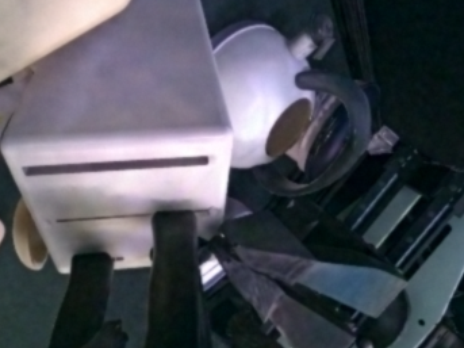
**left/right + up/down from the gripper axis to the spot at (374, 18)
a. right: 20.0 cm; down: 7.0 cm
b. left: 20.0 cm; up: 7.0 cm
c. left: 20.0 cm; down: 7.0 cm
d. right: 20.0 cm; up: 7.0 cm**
d

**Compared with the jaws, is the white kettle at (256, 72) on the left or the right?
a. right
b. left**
a

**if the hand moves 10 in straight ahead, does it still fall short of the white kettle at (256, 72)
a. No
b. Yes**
a

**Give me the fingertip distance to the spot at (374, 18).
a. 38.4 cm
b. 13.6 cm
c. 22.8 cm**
a

